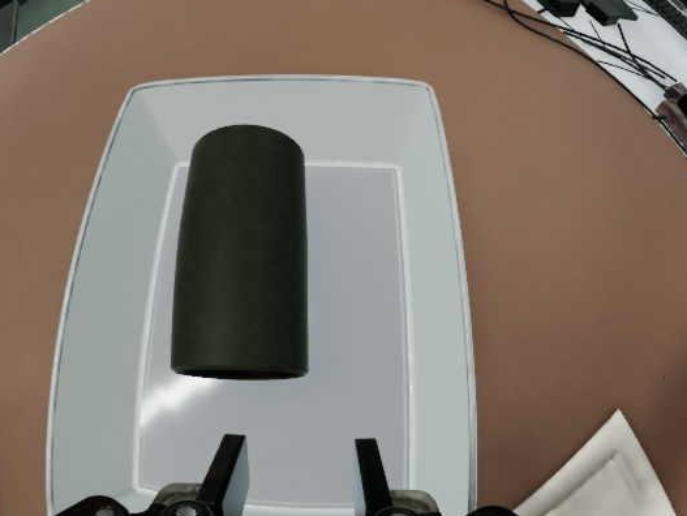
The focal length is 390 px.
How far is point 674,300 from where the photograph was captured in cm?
32.4

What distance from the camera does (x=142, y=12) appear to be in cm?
45.7

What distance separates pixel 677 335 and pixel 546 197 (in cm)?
21.8

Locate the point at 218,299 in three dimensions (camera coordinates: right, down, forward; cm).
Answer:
(-7.0, 2.4, 21.1)

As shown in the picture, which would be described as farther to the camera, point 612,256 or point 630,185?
point 630,185

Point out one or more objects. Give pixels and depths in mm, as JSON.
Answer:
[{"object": "dark vase", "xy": [258, 292], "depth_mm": 218}]

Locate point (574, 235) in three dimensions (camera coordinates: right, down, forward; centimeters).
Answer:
(23.2, -2.0, 34.5)

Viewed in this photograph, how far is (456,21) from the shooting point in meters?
0.459

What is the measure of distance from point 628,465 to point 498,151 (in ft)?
1.114

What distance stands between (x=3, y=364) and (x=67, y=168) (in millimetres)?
224

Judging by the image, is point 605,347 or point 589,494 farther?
point 605,347

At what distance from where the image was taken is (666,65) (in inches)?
19.27

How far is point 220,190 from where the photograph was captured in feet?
0.776

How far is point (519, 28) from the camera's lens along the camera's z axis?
1.529 feet

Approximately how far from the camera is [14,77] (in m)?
0.412

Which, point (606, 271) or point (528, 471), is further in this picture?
point (606, 271)

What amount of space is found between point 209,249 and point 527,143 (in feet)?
1.131

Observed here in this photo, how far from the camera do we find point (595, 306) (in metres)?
0.319
